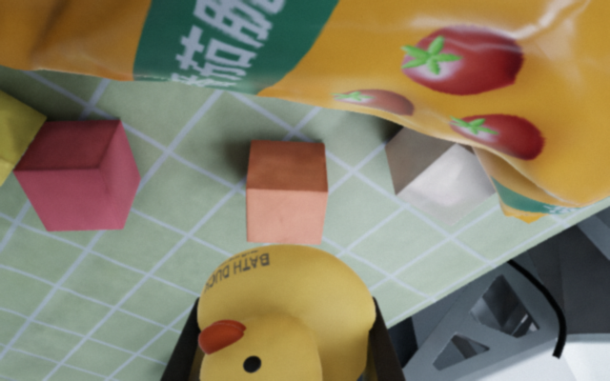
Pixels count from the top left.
What is the distance between the camera and the pink cube seen at <59, 170>?
[A] 37.7 centimetres
[B] 73.9 centimetres
[C] 145.1 centimetres
[D] 19.2 centimetres
Answer: [D]
Work out how far point <9, 3> is from the orange block seen at <274, 170>.
[A] 43.0 centimetres
[B] 22.6 centimetres
[C] 81.8 centimetres
[D] 11.9 centimetres
Answer: [D]
Need the closer of point <273, 364> and the orange block seen at <274, 170> to the camera.
[A] point <273, 364>
[B] the orange block seen at <274, 170>
Answer: [A]
